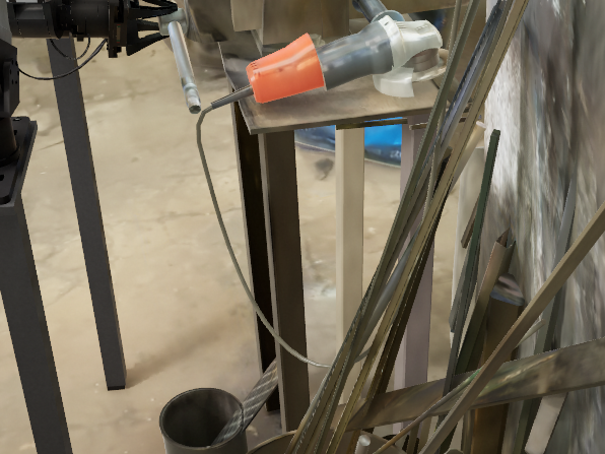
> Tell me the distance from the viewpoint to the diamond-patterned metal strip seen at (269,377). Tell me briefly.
Roughly 1.88 meters.
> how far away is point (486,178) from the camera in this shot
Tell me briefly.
I'd estimate 1.07 meters.
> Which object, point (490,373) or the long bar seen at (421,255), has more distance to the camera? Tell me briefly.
Looks like the long bar seen at (421,255).
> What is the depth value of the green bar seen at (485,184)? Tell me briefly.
The camera is 1.08 meters from the green bar seen at (485,184).
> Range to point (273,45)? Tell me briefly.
1.57 meters from the camera.
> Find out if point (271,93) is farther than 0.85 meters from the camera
Yes
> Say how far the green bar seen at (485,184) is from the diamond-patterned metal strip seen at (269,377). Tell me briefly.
Roughly 0.89 meters in a straight line.
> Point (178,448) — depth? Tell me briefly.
Approximately 1.88 meters.
